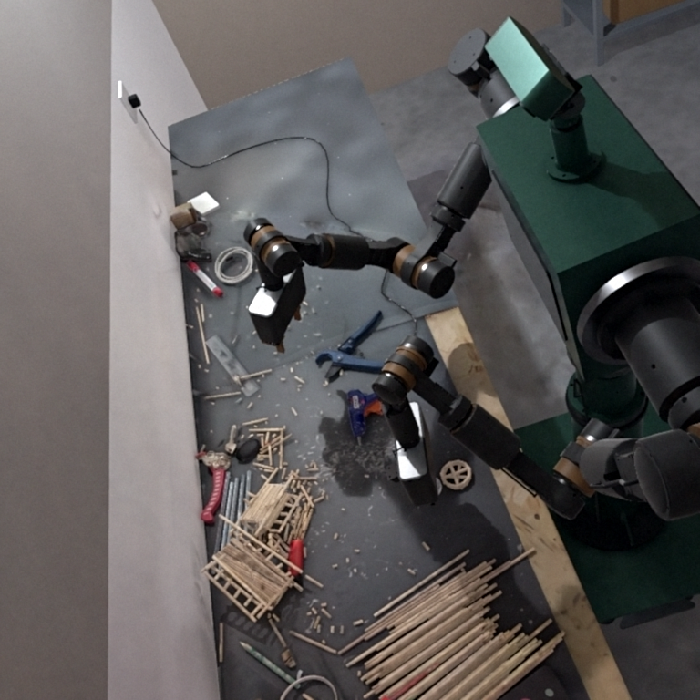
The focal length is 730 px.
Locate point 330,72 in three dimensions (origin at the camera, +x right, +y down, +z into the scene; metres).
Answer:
(-0.061, -0.867, 2.274)

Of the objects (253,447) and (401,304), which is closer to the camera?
(253,447)

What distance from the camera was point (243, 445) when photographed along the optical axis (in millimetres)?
1475

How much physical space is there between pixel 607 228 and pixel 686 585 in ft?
3.26

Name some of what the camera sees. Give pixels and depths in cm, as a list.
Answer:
- wooden stick structure [263,519]: 131.2 cm
- blue cutting pliers [367,365]: 150.1 cm
- stick cart model [267,592]: 125.0 cm
- blue hot glue gun [358,405]: 144.2 cm
- translucent flat strip [217,347]: 167.9 cm

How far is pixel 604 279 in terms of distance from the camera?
0.86m

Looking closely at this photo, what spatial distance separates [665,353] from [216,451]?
3.175ft

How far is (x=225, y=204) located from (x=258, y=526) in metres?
1.02

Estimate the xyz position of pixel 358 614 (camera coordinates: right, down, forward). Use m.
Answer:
(0.014, 0.440, 1.210)

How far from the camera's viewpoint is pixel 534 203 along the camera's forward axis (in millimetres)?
912

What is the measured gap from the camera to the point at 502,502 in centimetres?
125.6

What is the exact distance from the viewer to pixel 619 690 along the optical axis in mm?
1038

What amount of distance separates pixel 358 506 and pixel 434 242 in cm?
49.9

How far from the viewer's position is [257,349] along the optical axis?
5.391 ft

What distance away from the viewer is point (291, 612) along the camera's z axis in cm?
124.6

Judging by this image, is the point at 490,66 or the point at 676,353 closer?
the point at 676,353

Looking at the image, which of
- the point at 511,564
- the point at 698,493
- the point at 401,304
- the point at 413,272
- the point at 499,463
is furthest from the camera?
the point at 401,304

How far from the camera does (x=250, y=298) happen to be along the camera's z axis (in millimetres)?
1752
